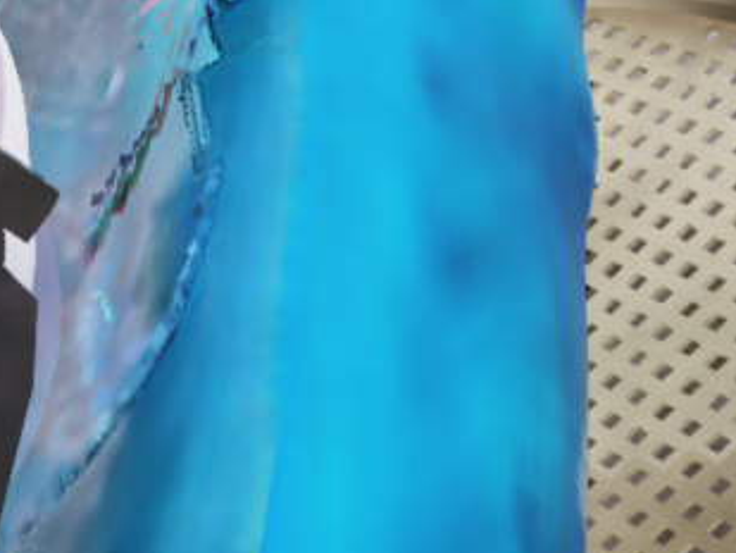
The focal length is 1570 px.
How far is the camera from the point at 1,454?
24.2cm

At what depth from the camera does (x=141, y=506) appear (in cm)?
29.4

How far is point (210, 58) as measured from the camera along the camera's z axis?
0.346 meters

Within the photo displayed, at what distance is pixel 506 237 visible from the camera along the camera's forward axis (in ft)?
1.187

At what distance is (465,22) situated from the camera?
0.381 metres

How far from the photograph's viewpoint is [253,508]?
0.932ft

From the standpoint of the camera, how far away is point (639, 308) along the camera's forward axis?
0.739m

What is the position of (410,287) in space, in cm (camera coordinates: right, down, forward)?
(0.9, 0.2, 33.1)

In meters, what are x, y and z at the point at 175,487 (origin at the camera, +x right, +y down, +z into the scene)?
(-0.036, 0.040, 0.291)

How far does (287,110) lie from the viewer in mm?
326

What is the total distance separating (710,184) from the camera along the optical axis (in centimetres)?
74.8
